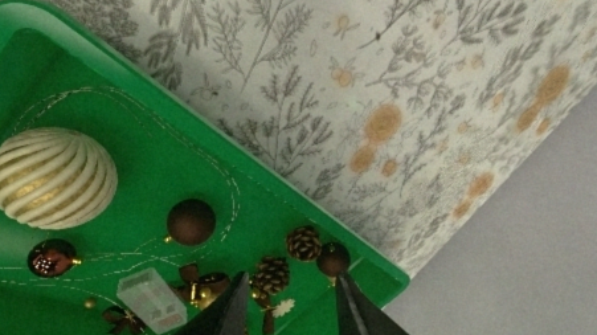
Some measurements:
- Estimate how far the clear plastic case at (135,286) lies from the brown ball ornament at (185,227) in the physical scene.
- Estimated: 91 millimeters.
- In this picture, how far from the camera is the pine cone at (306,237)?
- Roughly 297 millimeters.
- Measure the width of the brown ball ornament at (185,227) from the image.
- Somewhere near 39 millimeters.
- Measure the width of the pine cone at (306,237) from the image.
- Approximately 38 millimeters.
